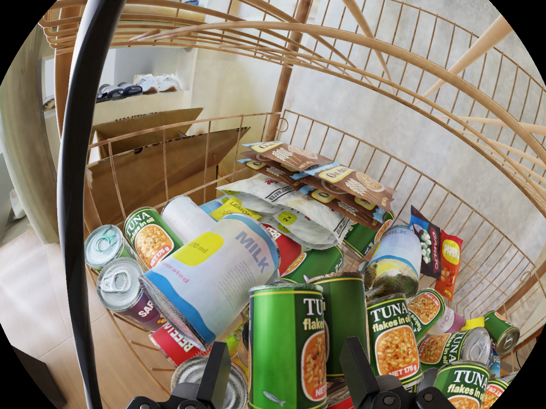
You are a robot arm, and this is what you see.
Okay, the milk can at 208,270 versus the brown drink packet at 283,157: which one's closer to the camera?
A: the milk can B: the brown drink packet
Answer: A
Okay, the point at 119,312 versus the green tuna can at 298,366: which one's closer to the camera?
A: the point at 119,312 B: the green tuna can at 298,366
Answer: B
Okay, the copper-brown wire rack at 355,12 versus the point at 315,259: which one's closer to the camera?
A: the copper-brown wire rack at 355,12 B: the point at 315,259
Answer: A
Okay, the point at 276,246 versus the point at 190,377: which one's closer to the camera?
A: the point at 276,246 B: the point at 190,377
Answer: B
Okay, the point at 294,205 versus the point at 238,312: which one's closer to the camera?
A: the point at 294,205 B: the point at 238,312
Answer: B
